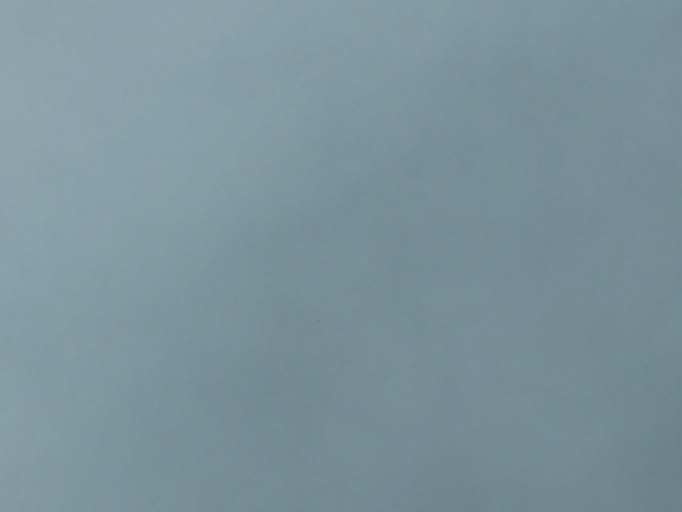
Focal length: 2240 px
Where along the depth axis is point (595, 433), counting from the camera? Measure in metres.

Depth: 0.246 metres.

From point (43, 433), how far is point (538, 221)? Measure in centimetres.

roughly 6.1 centimetres

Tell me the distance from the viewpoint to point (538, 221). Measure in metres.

I'd estimate 0.256 metres.

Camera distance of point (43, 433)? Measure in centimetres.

24.8 centimetres or so.

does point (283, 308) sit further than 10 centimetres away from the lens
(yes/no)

yes

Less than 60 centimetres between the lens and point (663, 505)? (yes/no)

yes

